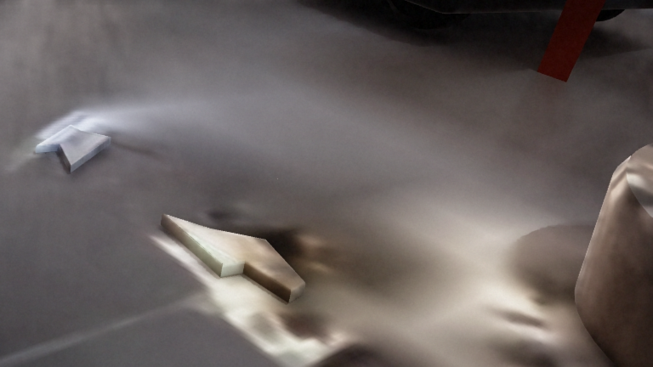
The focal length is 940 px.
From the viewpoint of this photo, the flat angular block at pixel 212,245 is 0.364 metres away.
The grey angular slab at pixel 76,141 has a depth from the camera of 0.437 metres.
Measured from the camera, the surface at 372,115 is 0.589 metres away.
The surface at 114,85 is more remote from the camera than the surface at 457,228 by 0.091 metres.
